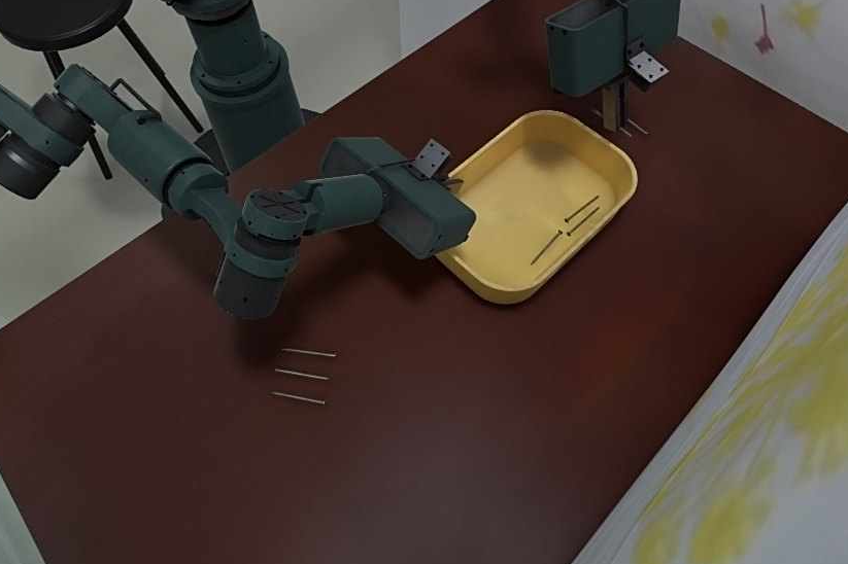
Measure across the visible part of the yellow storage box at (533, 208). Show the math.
Physical size ≈ 16.9 cm
Endpoints: (478, 150), (576, 253)
Apparent size = √((576 - 478)² + (253 - 150)²) = 142 px
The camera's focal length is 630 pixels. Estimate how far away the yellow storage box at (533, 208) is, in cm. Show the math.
Distance = focal length · physical size / apparent size = 630 · 16.9 / 142 = 75.0 cm
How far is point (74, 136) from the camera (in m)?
0.63
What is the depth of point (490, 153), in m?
0.76
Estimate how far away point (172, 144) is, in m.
0.56
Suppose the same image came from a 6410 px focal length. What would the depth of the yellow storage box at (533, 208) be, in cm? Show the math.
Distance = focal length · physical size / apparent size = 6410 · 16.9 / 142 = 762.9 cm
